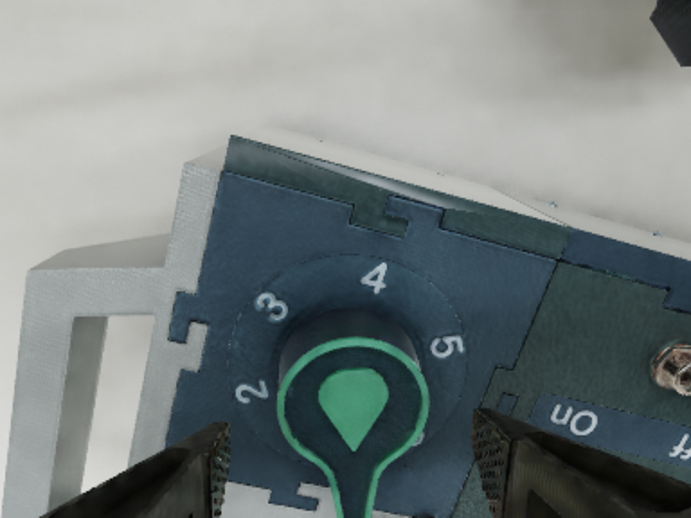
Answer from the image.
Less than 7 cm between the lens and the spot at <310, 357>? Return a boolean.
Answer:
false
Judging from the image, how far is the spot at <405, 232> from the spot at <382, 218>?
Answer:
8 mm
